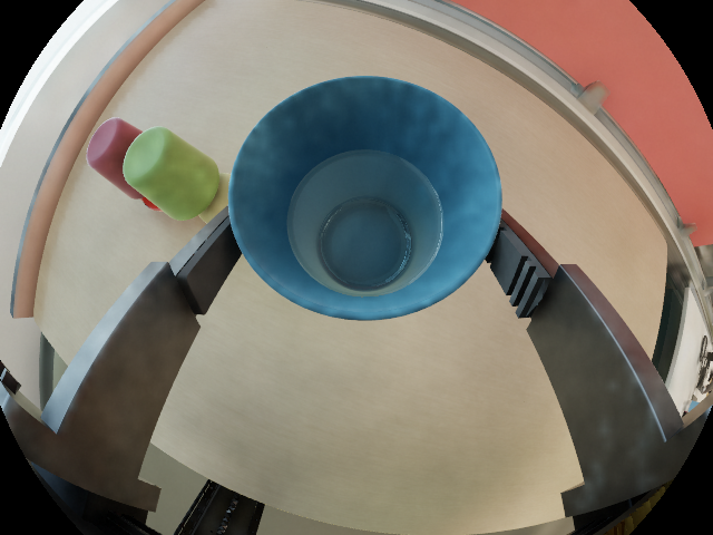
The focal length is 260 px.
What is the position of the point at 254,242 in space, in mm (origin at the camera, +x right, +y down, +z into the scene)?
(-28, -7, 69)

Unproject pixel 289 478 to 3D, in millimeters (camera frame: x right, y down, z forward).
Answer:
(-100, 315, 295)

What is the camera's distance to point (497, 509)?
314mm

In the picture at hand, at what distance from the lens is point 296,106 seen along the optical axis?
0.243ft

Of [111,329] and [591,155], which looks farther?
[591,155]

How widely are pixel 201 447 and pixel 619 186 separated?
1006 mm

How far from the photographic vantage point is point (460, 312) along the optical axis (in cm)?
33.1

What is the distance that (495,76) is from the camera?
1.220 feet

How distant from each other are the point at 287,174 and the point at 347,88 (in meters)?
0.039

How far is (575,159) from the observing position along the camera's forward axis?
1.230 ft

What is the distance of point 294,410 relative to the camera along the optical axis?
0.305m

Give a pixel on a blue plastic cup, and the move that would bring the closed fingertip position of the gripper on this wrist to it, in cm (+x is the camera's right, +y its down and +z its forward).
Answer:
(357, 229), offset (-0.3, 1.0, 0.7)

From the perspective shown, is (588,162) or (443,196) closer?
(443,196)

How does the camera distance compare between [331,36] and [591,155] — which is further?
[591,155]

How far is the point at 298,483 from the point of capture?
29.5cm

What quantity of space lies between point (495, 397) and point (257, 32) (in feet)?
2.510

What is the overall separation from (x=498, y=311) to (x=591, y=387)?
0.350 metres

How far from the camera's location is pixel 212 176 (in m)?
0.220

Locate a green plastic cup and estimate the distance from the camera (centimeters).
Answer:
(184, 174), 18.0 centimeters
